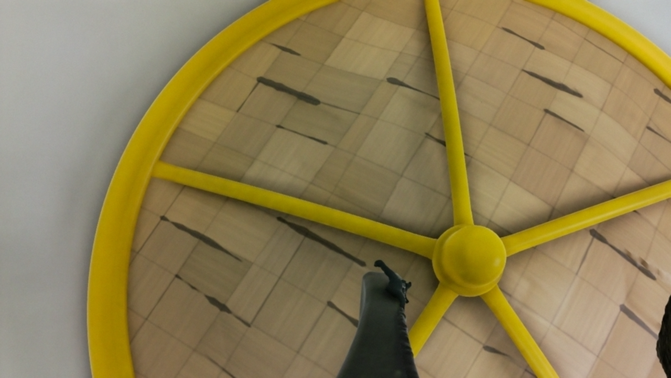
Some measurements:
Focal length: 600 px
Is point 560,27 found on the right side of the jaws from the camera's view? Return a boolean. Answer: true
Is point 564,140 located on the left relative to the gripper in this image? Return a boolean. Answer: false
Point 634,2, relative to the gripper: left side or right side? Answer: right
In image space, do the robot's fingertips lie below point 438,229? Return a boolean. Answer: true
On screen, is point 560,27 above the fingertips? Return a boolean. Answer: true
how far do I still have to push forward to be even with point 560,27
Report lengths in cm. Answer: 10.7 centimeters
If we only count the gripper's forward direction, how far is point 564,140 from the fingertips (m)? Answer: 0.075 meters
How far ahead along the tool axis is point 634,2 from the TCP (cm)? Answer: 13.8 centimeters
